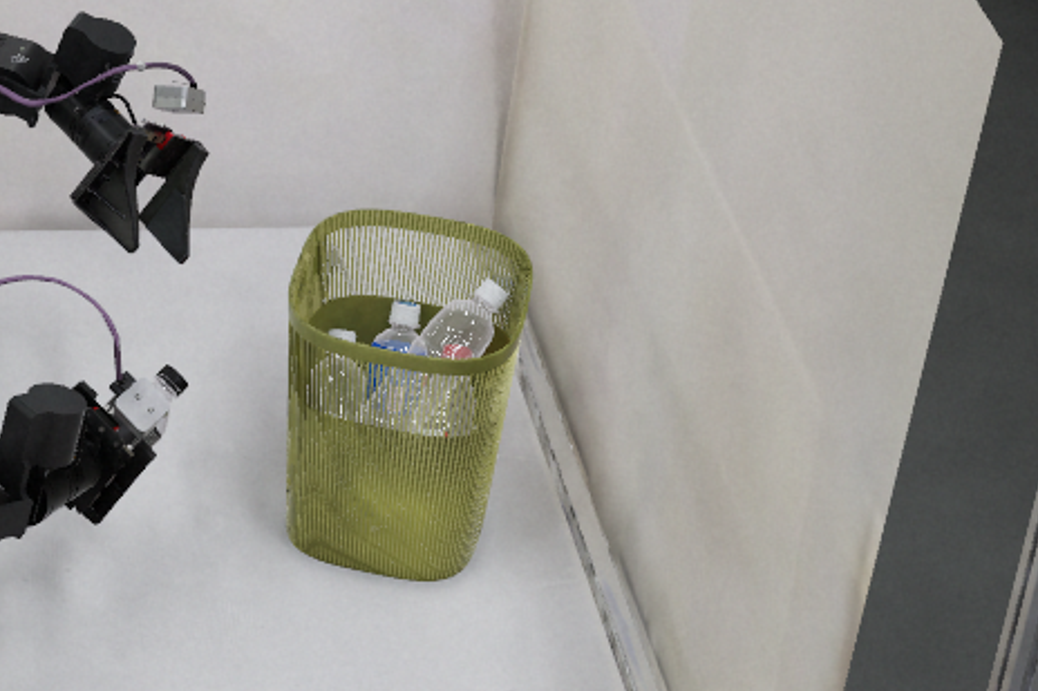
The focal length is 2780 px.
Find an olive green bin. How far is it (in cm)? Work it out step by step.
Location: (379, 481)
Edges: (353, 569), (424, 215)
Size in the image = sqrt((424 - 353)^2 + (569 - 215)^2) = 361 px
True size: about 37.5 cm
Depth = focal length * true size / size in the image = 2780 * 37.5 / 361 = 288.8 cm
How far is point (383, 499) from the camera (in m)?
2.824
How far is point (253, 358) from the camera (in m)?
3.200
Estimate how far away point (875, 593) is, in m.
4.081
